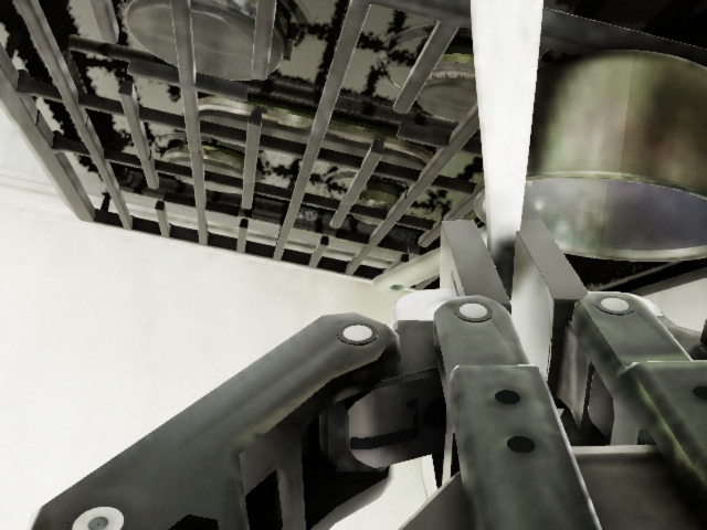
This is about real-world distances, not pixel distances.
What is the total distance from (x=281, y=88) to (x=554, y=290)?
621 millimetres

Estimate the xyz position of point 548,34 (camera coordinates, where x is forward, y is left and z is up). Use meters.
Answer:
(0.440, -0.104, 0.123)

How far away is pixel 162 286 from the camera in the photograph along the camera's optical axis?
1.208 meters

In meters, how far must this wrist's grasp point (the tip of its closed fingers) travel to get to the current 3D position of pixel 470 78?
0.454

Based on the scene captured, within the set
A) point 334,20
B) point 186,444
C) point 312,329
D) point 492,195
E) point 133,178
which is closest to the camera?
point 186,444

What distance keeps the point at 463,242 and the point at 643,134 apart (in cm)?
29.3

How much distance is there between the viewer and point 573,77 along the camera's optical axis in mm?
439

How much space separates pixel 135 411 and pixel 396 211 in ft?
1.842

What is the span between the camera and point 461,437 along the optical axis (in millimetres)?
93

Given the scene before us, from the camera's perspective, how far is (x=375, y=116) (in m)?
0.744

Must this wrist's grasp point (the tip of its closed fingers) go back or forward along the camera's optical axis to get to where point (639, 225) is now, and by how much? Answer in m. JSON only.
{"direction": "forward", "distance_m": 0.364}

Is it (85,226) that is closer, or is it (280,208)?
(280,208)

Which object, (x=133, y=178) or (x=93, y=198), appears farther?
(x=93, y=198)

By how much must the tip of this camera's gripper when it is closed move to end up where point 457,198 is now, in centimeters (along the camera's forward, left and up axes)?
(77.6, -9.2, 7.6)

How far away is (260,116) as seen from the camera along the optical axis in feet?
2.142

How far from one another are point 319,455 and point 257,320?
3.615 feet

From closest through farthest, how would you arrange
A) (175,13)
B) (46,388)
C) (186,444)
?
1. (186,444)
2. (175,13)
3. (46,388)

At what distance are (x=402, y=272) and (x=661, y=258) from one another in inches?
7.33

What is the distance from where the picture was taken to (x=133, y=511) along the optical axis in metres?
0.086

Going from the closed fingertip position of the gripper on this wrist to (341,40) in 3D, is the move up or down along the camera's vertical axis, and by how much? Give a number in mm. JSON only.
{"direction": "up", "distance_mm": 133}

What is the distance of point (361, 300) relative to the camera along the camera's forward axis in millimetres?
1254

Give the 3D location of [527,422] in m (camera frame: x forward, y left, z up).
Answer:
(0.092, -0.019, -0.018)

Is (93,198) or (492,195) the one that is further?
(93,198)

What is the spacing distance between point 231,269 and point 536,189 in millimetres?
753

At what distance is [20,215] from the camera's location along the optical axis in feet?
3.911

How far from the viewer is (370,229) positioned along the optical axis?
43.73 inches

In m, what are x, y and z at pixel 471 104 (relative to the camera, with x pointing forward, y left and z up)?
(0.627, -0.089, 0.122)
